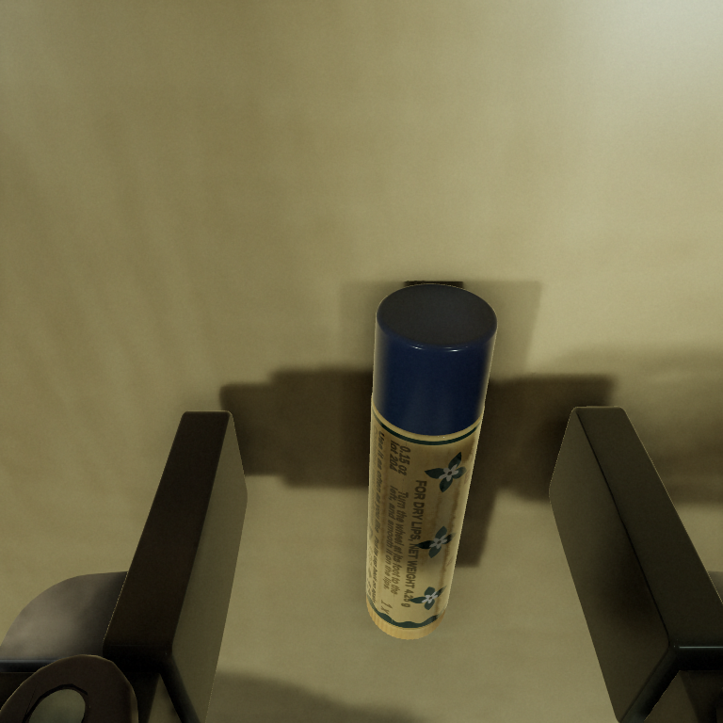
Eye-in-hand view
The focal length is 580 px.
At what distance from the camera does the spot at (216, 387) appear in metres? Tell me briefly. -> 0.092 meters or so.
How far do you reckon the spot at (257, 639) is from the spot at (159, 617) in metres? Tell me briefly. -> About 0.089 meters.
Along the viewing direction, how far away is the spot at (159, 617) in metres? Tell me briefly. -> Depth: 0.061 meters.
What's the distance from my viewpoint to the spot at (283, 107) in metres? Tell me briefly. -> Estimated at 0.067 meters.
quick q: the spot at (573, 553) farther from cam than the spot at (40, 626)? (Y/N) -> Y
Guess how far the spot at (257, 639) is from the lens. Measure in metres. Tell me briefly. -> 0.140 meters.
Please tell me the depth of the spot at (481, 469) as seen from the camera. Measure in metres. Tell me briefly. -> Somewhere near 0.104 meters.
